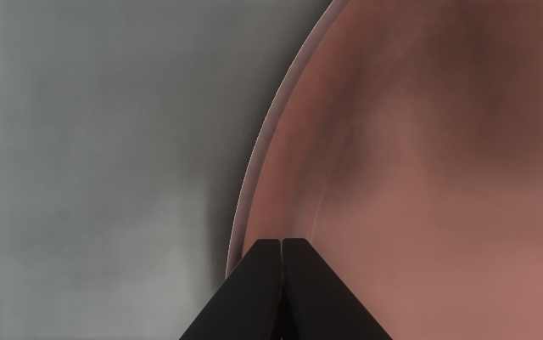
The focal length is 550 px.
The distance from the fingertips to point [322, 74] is 40 millimeters.
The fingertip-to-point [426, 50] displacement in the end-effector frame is 34 millimeters to the right, 26 millimeters up and 46 millimeters forward.
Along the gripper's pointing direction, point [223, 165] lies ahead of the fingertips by 32 millimeters.
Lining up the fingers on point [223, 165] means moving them 12 millimeters to the left and 3 millimeters up.
